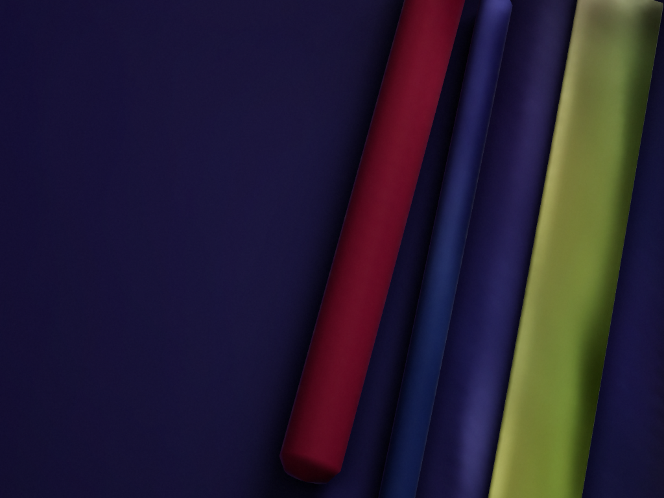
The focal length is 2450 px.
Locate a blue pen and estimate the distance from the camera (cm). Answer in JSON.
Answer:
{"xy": [489, 24], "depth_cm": 57.6}

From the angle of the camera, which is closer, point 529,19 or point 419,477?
point 419,477

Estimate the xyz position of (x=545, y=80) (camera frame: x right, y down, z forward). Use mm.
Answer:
(51, -40, 579)

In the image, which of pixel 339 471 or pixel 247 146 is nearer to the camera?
pixel 339 471

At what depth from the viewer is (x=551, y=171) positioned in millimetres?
568

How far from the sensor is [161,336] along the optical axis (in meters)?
0.56

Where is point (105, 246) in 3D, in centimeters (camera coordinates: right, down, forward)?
(-5.2, -0.1, 56.6)

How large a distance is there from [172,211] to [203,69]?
0.04m

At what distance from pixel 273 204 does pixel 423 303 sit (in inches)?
1.75

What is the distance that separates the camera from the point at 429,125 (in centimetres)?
56.6

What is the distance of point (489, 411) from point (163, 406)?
74mm

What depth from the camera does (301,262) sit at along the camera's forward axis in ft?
1.85

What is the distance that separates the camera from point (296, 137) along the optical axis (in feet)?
1.89

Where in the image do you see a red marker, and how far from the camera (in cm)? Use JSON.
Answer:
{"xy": [388, 188], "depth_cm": 55.5}

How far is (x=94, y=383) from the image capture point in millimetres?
555

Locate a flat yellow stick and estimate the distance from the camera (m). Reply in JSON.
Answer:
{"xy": [616, 65], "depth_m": 0.577}

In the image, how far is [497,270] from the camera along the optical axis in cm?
56.3

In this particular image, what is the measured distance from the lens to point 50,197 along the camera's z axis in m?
0.57

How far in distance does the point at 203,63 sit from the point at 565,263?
99mm
